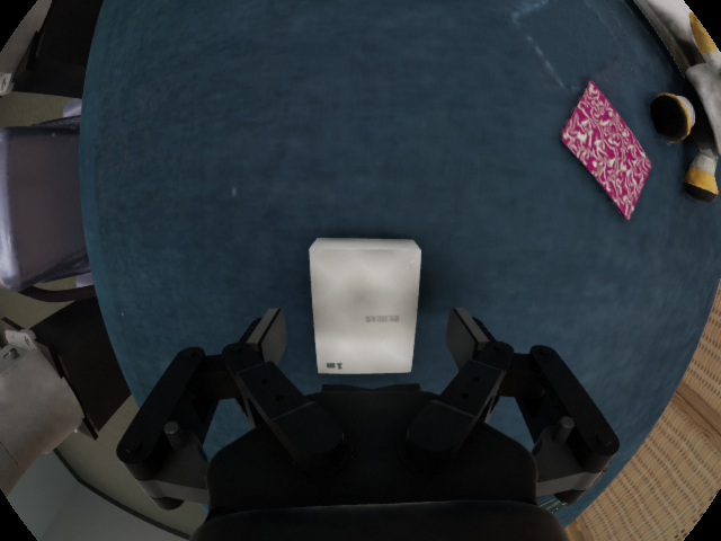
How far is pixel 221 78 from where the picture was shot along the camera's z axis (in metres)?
0.133

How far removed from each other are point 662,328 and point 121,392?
0.736m

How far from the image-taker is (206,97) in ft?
0.449

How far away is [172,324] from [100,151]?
0.147m

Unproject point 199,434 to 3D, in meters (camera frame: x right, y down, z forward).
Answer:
(-0.056, 0.057, 0.079)

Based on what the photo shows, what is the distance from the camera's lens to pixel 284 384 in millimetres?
76

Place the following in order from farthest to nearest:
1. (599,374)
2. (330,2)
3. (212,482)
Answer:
(599,374), (330,2), (212,482)

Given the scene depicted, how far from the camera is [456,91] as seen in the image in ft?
0.445

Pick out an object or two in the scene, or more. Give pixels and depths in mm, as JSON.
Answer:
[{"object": "pink patterned box", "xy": [608, 160], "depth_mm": 136}, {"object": "small white box", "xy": [357, 298], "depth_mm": 146}]

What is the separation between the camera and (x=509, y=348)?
0.100 meters

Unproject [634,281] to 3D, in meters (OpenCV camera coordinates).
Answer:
(0.232, 0.009, 0.168)

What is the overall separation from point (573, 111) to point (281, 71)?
0.602ft

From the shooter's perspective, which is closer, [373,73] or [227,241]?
[373,73]

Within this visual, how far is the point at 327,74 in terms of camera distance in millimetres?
135

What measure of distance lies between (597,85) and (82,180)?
39.5 cm

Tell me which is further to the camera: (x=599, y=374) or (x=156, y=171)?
(x=599, y=374)

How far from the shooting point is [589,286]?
170 mm

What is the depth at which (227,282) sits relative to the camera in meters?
0.173
